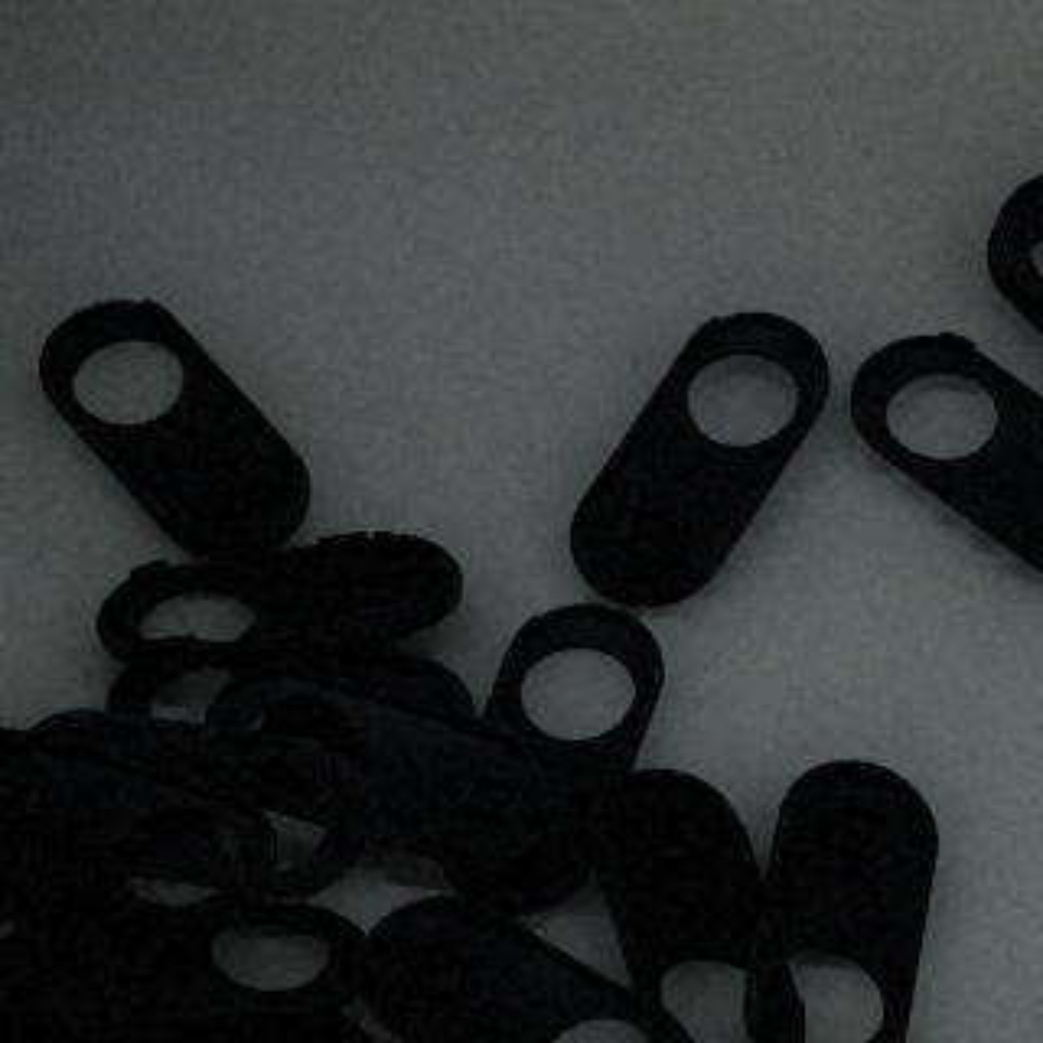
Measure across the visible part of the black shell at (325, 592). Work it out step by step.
Real size ≈ 3.3 cm
Endpoints: (95, 625), (462, 573)
Size in the image = √((462 - 95)² + (625 - 573)²) = 371 px
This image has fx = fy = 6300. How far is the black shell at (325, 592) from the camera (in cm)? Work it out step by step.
Distance = focal length · real size / size in the image = 6300 · 3.3 / 371 = 56.0 cm
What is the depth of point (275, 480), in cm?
56.9
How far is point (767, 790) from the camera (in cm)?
55.2
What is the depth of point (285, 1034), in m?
0.54
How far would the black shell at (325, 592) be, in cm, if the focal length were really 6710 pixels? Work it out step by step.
Distance = focal length · real size / size in the image = 6710 · 3.3 / 371 = 59.7 cm
